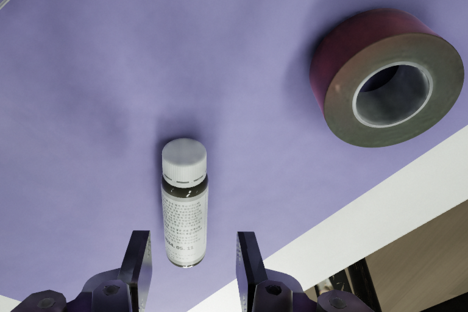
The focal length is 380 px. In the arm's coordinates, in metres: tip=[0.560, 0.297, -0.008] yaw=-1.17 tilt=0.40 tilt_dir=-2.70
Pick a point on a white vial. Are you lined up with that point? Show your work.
White vial: at (191, 173)
Going straight down, the gripper lands at: (193, 208)
Error right in the image ≈ 0.000 m
Error up in the image ≈ 0.022 m
Image right, in the arm's axes = (cos(yaw), sin(yaw)) = (cos(-1.17), sin(-1.17)) = (0.390, -0.921)
Image up, in the arm's axes = (-sin(yaw), cos(yaw)) = (0.921, 0.390)
Move = error right · image right + error up · image up = 0.000 · (0.390, -0.921) + 0.022 · (0.921, 0.390) = (0.020, 0.009) m
Goal = tip + move = (0.560, 0.297) + (0.020, 0.009) = (0.580, 0.306) m
Length of the move = √(0.020² + 0.009²) = 0.022 m
Lined up (within 0.02 m)? 0.022 ≥ 0.02, so no
